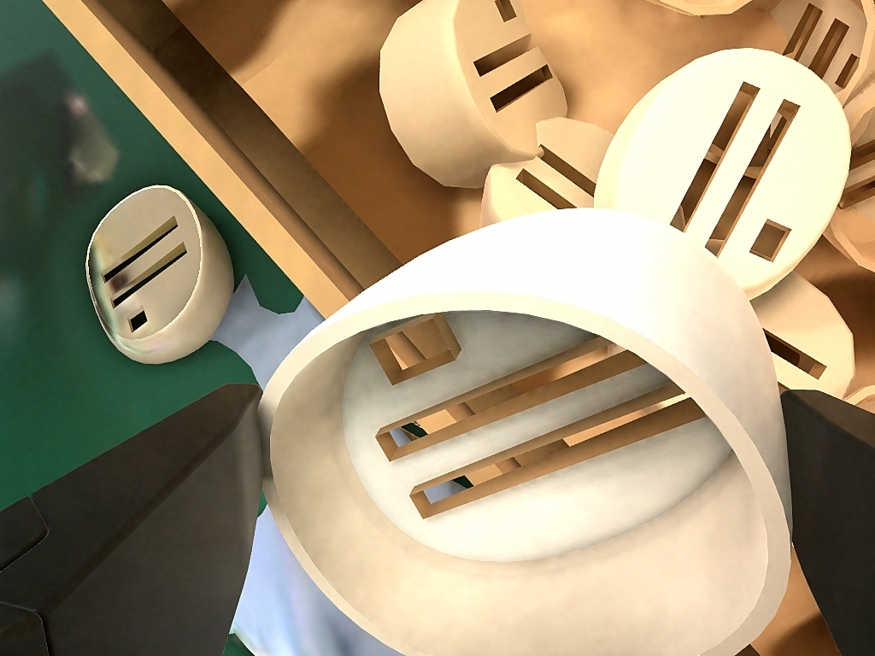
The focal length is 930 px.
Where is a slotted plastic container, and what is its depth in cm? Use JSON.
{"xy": [634, 495], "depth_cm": 12.0}
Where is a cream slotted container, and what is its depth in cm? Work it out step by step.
Position in the image: (186, 320)
Edges: (122, 200), (196, 350)
Apparent size = √((196 - 122)² + (350 - 200)²) = 167 px
Physical size ≈ 6.1 cm
Depth = focal length × physical size / apparent size = 930 × 6.1 / 167 = 34.0 cm
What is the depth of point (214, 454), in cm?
8.6
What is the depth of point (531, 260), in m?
0.090
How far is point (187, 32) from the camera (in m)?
0.322
